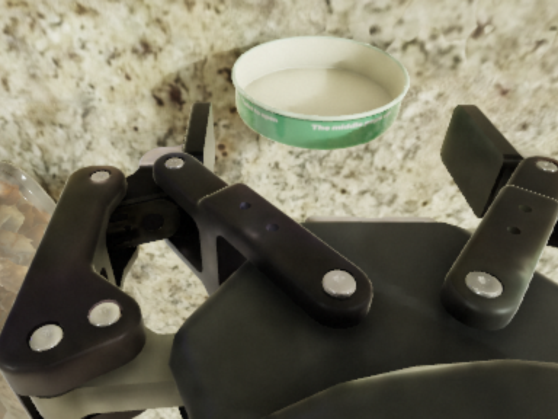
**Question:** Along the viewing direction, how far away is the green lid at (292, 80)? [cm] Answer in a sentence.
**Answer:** Along the camera's viewing axis, the green lid at (292, 80) is 21.1 cm out.

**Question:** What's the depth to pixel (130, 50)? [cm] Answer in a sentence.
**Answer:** In this image, the depth of pixel (130, 50) is roughly 21.0 cm.

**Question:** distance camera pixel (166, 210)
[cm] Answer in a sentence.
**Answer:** Seen from the camera, pixel (166, 210) lies at a depth of 11.3 cm.

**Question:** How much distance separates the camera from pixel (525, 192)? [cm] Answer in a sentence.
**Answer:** Seen from the camera, pixel (525, 192) lies at a depth of 10.1 cm.

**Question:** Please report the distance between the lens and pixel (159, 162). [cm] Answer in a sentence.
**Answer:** Pixel (159, 162) lies at roughly 11.1 cm from the camera.

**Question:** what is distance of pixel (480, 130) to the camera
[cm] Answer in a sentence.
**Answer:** The estimated depth of pixel (480, 130) from the camera is 13.9 cm.

